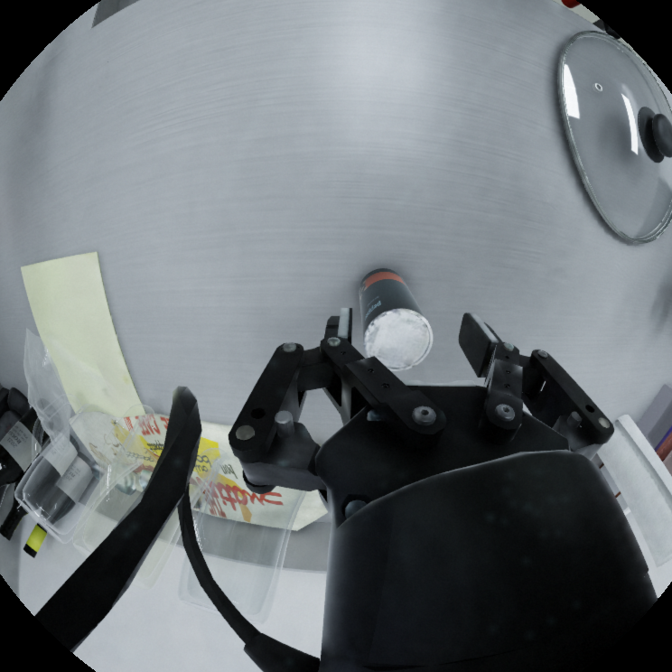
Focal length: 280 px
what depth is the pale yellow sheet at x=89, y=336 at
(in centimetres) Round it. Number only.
27

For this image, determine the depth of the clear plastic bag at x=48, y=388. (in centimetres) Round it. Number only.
28

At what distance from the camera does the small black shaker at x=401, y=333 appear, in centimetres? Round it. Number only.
16

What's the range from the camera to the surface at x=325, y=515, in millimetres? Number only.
424

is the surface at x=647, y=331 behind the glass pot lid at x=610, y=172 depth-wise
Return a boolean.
true

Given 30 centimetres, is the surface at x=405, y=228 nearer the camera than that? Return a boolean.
true

